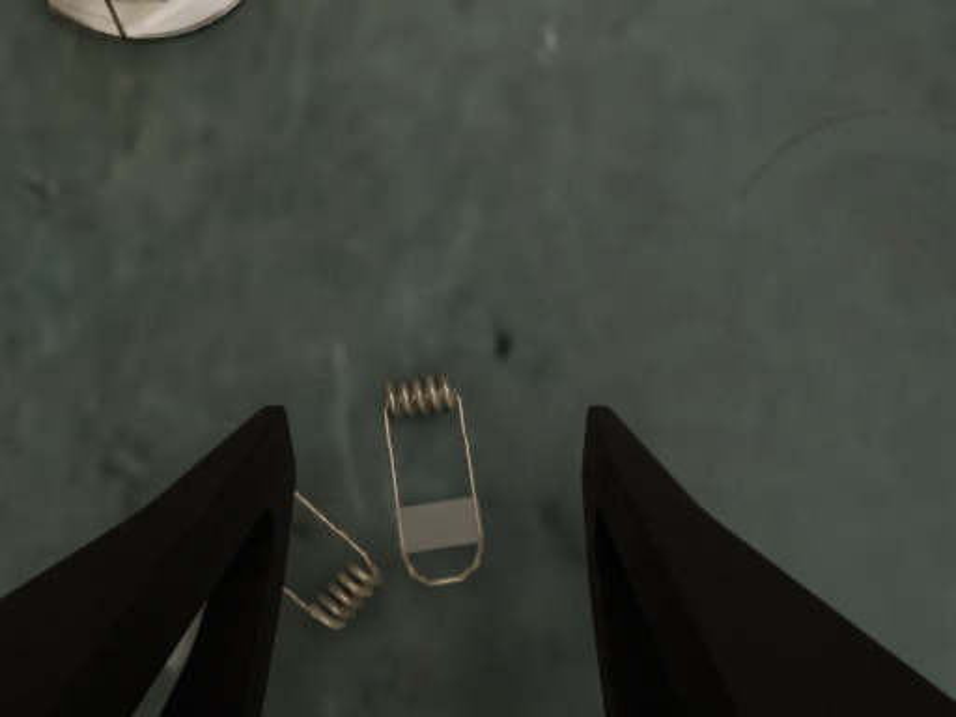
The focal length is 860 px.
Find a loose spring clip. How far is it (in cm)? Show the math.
Pixel: (430, 536)
Edges: (392, 485), (474, 473)
Size in the image = sqrt((474 - 392)^2 + (485 - 473)^2) = 83 px
Actual size: about 1.6 cm
Distance from the camera = focal length * actual size / size in the image = 860 * 1.6 / 83 = 16.6 cm
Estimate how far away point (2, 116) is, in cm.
17.5
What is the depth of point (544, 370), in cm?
17.2
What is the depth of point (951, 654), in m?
0.168
